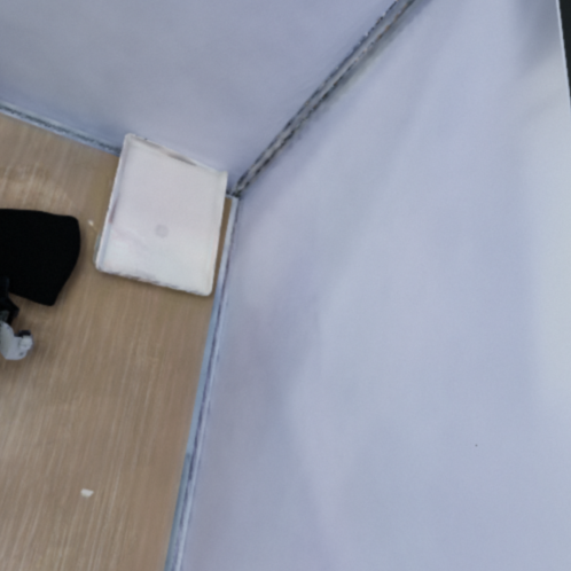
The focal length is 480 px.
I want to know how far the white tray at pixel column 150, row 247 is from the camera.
1244 mm.
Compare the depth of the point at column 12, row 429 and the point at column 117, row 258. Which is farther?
The point at column 117, row 258.
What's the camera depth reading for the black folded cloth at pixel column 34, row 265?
1064 mm.
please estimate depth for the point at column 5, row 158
1138 mm.
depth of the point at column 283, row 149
1218 mm.
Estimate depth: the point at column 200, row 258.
1301 mm.
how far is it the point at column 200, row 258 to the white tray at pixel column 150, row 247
132 mm.
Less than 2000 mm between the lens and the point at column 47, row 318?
Yes.
